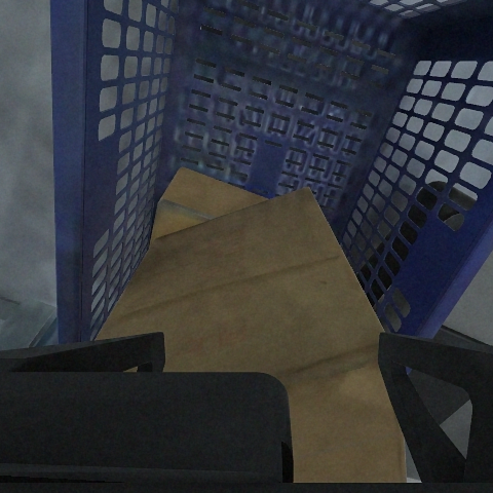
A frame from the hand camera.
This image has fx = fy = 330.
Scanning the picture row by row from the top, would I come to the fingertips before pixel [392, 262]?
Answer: No.
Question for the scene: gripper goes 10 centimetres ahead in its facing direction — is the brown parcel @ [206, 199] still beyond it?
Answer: Yes.
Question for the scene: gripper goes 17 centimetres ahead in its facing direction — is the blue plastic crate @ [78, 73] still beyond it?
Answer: No.
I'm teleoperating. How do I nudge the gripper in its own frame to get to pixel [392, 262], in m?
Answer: 0.176 metres to the right, 0.046 metres down, 0.341 metres forward.
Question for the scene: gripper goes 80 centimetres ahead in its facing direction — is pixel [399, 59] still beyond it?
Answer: No.
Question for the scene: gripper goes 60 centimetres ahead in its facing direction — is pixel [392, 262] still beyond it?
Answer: No.
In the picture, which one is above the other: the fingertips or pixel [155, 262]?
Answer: Pixel [155, 262].
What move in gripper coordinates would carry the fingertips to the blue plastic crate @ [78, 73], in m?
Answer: 0.116 metres to the left, 0.132 metres up, 0.085 metres forward.
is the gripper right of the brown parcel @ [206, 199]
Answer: Yes.
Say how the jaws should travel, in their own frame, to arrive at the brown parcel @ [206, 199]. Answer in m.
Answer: 0.081 metres to the left, 0.047 metres up, 0.290 metres forward.
